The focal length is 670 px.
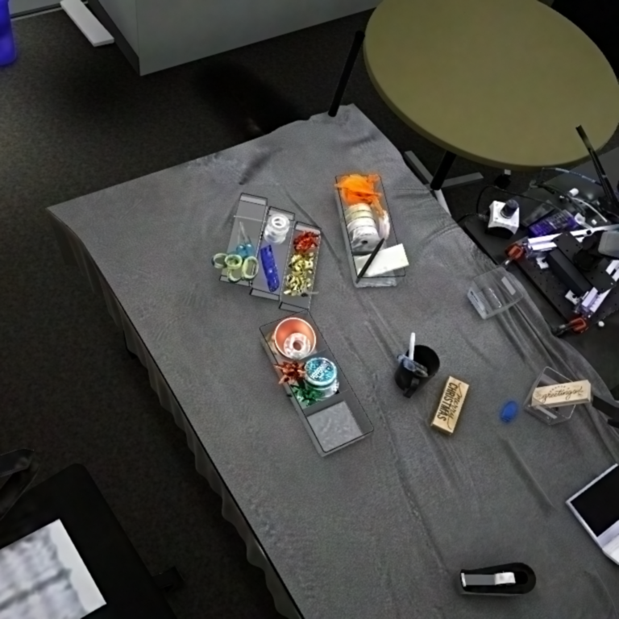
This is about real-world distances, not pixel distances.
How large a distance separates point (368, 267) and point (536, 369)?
0.493m

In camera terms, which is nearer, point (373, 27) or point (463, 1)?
point (373, 27)

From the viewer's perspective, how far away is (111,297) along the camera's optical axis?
1683mm

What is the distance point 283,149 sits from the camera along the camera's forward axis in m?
1.913

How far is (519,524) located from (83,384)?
56.95 inches

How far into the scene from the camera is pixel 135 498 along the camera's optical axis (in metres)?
2.074

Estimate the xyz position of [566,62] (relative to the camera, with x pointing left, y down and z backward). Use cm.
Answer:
(-90.5, -87.1, -235.2)

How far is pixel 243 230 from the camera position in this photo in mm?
1637

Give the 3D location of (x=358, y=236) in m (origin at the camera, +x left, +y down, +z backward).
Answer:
(-0.125, -0.187, -1.711)

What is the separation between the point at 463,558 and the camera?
1423 mm

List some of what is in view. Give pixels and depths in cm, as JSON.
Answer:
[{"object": "tray", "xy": [327, 433], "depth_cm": 150.6}, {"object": "stop button box", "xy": [497, 222], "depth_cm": 183.9}, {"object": "chair", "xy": [106, 556], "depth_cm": 155.2}, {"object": "clear container", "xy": [560, 415], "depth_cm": 154.2}, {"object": "clear plastic holder", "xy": [511, 292], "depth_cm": 172.8}]

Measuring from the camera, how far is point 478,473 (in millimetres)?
1525

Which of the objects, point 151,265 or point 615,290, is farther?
point 615,290

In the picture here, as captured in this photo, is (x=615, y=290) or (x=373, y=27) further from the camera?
(x=373, y=27)

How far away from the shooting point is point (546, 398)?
1595mm

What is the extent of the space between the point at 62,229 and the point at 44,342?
27.21 inches

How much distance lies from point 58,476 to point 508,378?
44.61 inches

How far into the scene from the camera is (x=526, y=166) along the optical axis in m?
2.065
